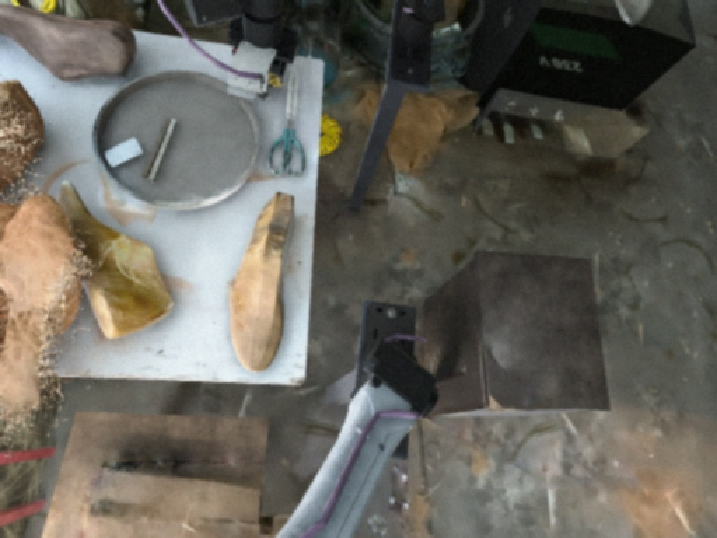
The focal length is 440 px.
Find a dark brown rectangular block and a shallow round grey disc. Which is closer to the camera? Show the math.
Dark brown rectangular block: at (511, 357), depth ≈ 94.1 cm
Shallow round grey disc: at (203, 175), depth ≈ 67.1 cm
Depths: 67.1 < 94.1
Answer: shallow round grey disc
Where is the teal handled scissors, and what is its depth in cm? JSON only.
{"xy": [286, 164], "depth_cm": 70.3}
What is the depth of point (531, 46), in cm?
133.9
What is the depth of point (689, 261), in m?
1.61
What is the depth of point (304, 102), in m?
0.76
